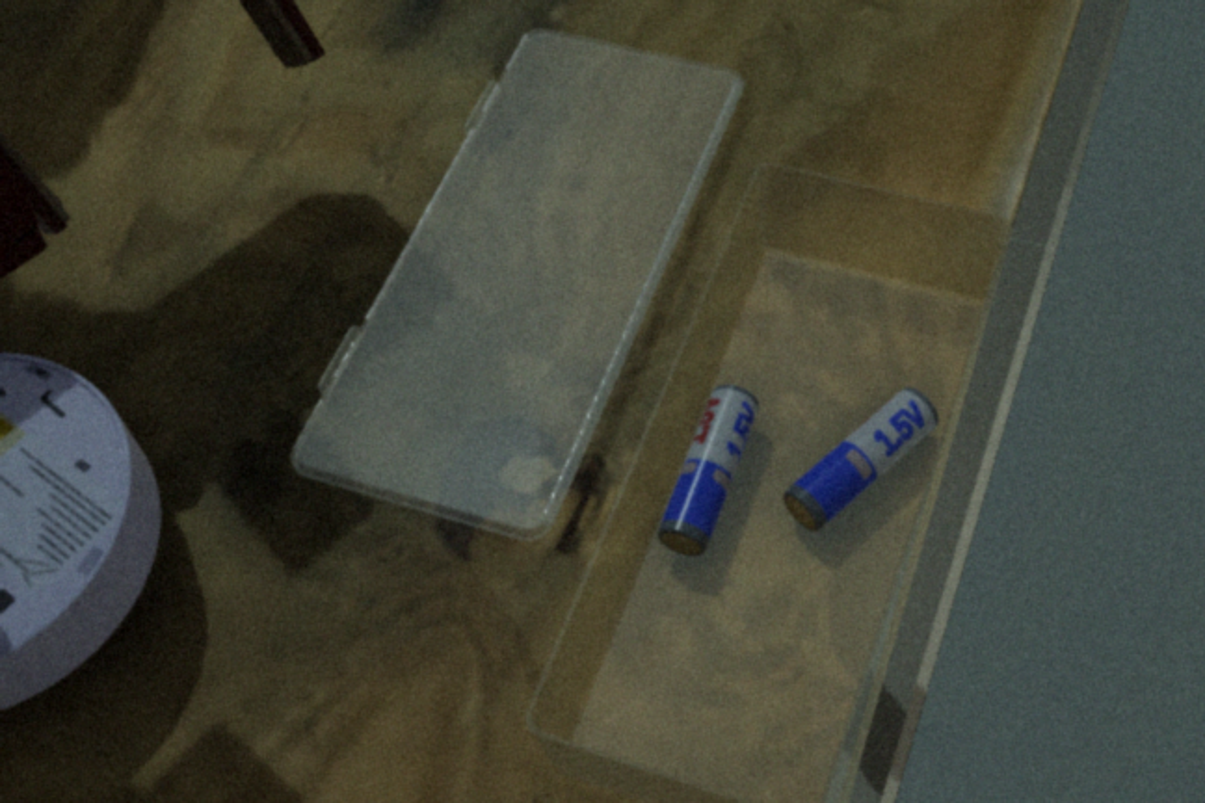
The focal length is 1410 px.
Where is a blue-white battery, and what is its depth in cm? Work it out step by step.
Position in the image: (852, 476)
Endpoints: (794, 517), (927, 398)
Span in the image = √((927 − 794)² + (517 − 398)²) = 178 px
Actual span ≈ 5.0 cm
Depth = focal length × actual span ÷ span in the image = 1410 × 5.0 ÷ 178 = 39.6 cm
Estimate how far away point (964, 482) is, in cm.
118.7
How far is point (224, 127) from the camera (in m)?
0.478
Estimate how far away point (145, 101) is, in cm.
48.6
